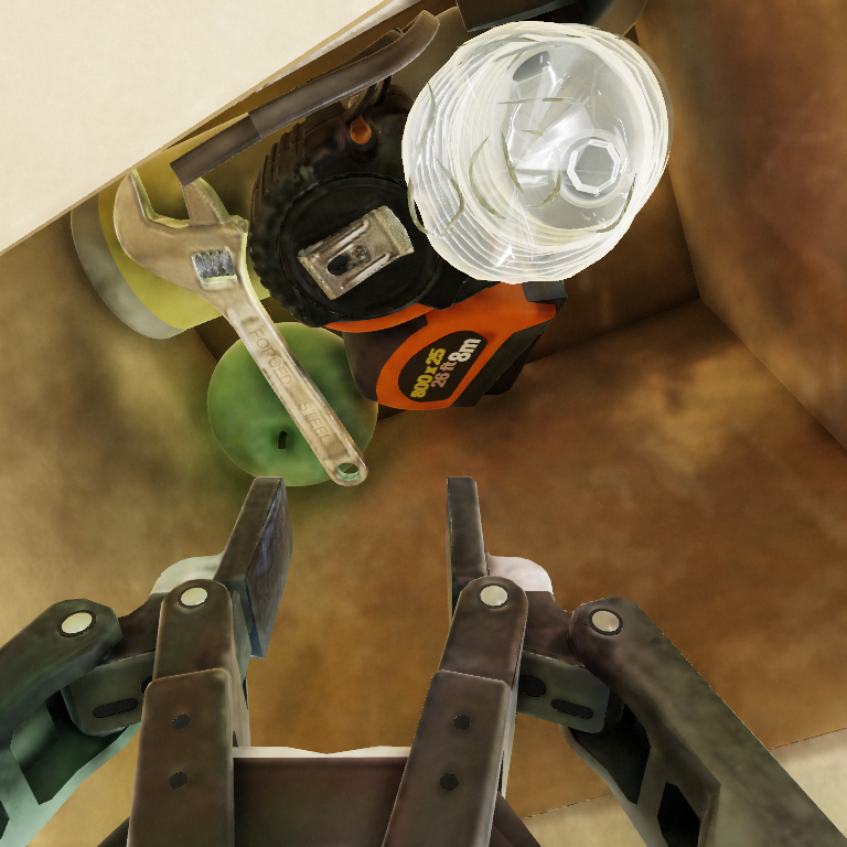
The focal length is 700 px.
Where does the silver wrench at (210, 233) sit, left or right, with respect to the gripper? Going by the photo, left.
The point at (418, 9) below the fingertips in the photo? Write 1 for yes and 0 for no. 0.
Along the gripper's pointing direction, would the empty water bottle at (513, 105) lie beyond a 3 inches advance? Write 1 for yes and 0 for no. 0
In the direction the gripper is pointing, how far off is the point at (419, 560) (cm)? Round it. Something like 6 centimeters.
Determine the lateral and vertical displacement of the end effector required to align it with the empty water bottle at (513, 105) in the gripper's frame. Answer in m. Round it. Move 0.03 meters to the right and 0.09 meters up.
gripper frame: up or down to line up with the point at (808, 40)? In the end effector's frame, pointing straight at the point at (808, 40) requires the gripper to move up.
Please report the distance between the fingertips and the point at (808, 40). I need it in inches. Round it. Something like 6 inches.
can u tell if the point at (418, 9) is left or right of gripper From what I can see, right.
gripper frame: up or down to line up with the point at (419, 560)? In the gripper's frame, pointing straight at the point at (419, 560) requires the gripper to move down.
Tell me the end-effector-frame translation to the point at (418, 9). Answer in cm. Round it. In the end effector's own frame, reaching the point at (418, 9) takes a move of 1 centimeter to the right, 11 centimeters up and 17 centimeters forward.
